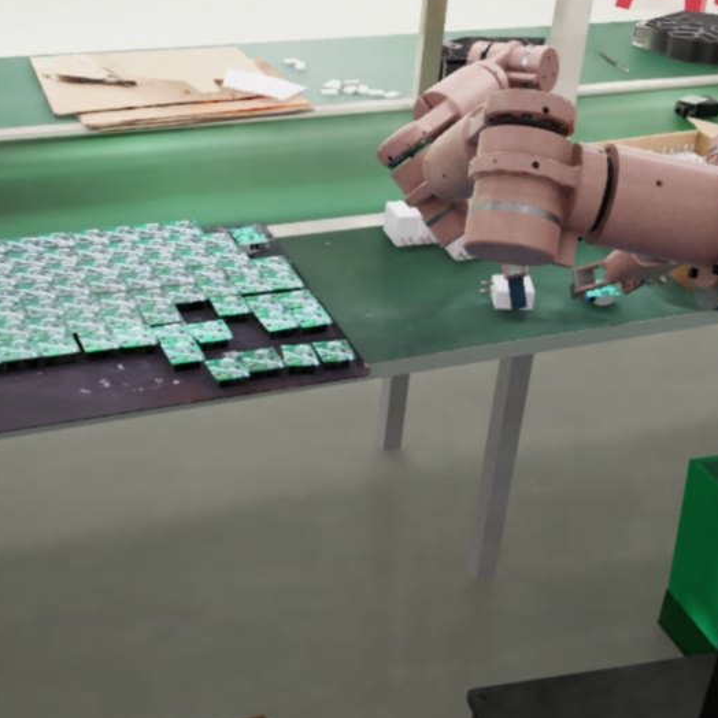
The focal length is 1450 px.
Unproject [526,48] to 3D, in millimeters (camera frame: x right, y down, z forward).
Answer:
(202, -373, 1745)

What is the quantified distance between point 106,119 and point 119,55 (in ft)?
0.964

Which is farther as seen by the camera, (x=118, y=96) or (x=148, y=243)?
(x=118, y=96)

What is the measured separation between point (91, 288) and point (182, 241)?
184 mm

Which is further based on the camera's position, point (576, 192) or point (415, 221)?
point (415, 221)

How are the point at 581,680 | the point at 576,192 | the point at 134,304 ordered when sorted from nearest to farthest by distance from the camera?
the point at 576,192 < the point at 134,304 < the point at 581,680

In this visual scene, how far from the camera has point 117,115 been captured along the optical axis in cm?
243.0

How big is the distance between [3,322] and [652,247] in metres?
0.867

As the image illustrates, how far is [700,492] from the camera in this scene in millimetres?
2420

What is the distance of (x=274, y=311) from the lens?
1887 millimetres

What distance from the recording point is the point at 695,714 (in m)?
1.976

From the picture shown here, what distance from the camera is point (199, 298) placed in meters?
1.901

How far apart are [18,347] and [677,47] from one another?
1.690m

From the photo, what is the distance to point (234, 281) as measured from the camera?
1.947 metres

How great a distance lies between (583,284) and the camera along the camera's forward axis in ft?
6.331

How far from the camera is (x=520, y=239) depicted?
1.260 m

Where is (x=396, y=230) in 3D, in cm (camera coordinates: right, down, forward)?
(5.5, -18.6, 210.8)
